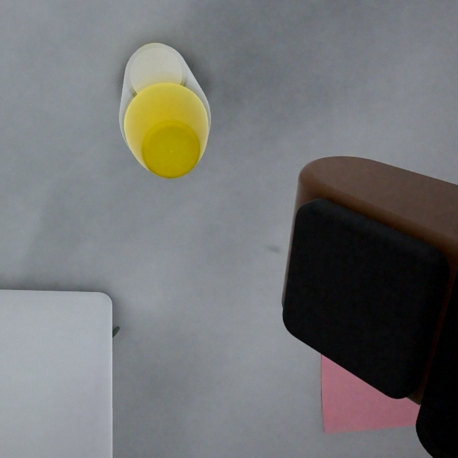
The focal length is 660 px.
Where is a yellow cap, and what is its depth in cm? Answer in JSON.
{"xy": [163, 131], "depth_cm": 13.8}
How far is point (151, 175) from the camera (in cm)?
28.4
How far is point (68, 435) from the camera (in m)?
0.199
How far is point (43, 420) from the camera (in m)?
0.205
